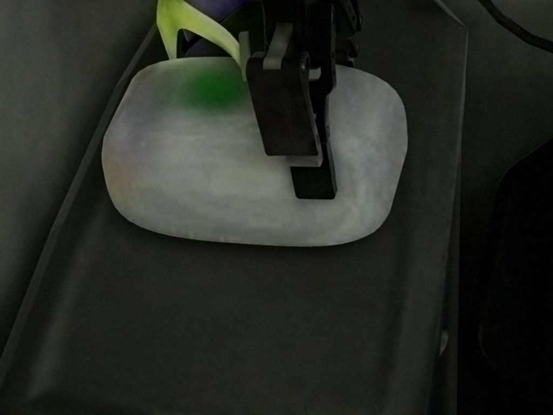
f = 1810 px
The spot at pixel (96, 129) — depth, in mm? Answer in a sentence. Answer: That's 1139 millimetres.
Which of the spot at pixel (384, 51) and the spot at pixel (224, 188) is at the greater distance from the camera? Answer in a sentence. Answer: The spot at pixel (384, 51) is the farther one.
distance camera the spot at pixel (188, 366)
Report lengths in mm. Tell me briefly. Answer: Estimated at 951 millimetres.
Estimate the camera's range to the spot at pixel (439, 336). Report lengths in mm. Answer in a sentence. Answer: It's 1026 millimetres away.
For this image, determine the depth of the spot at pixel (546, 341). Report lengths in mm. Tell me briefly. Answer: About 1282 millimetres from the camera.
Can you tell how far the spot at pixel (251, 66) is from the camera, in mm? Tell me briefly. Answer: About 876 millimetres.
